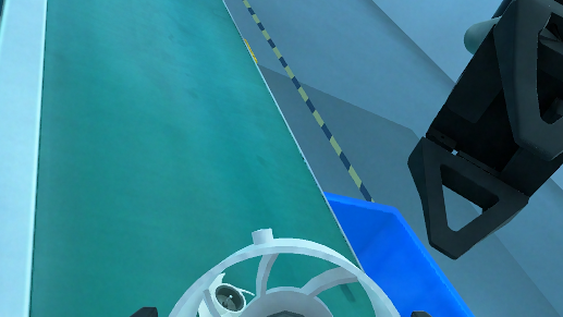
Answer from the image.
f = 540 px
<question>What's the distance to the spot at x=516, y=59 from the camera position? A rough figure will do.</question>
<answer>Around 22cm</answer>
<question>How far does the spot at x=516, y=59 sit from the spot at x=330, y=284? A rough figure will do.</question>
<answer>Around 14cm</answer>
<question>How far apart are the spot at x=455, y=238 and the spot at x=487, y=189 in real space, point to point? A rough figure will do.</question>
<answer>Around 5cm</answer>
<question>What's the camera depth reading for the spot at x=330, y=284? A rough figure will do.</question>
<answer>Around 13cm</answer>
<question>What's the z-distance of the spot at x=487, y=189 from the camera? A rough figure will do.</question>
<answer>Around 29cm</answer>
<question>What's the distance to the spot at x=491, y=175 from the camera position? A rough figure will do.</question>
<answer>Around 30cm</answer>
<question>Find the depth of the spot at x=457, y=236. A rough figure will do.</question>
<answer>Around 26cm</answer>
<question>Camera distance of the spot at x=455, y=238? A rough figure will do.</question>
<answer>Around 25cm</answer>
